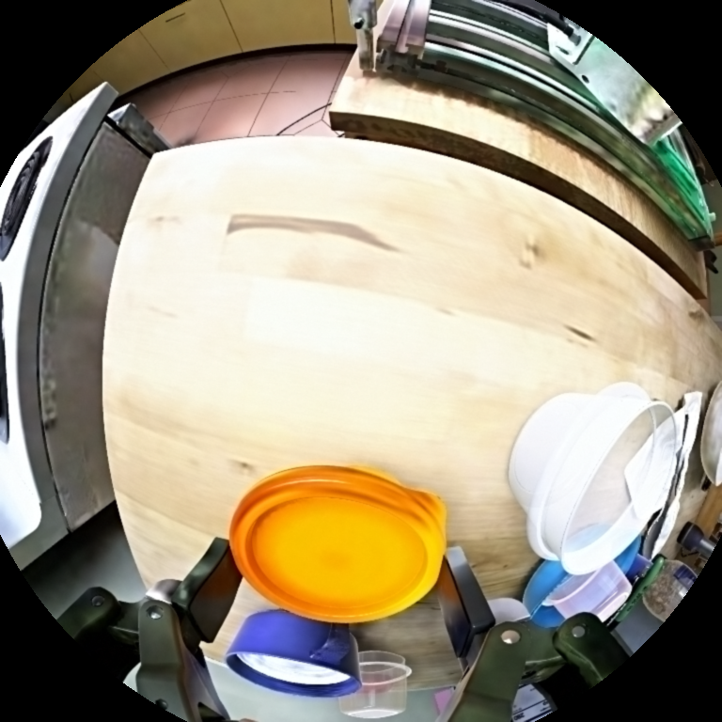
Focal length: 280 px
Image-frame vertical shift to point the gripper at the blue round container @ (281,641) ... Down.
the frosted round tub @ (604,475) distance (gripper tips) ... 16.3cm.
TCP approach offset of the blue round container @ (281,641) ... 1.2cm.
the blue round container @ (281,641) sideways correction ... Left 4.4cm.
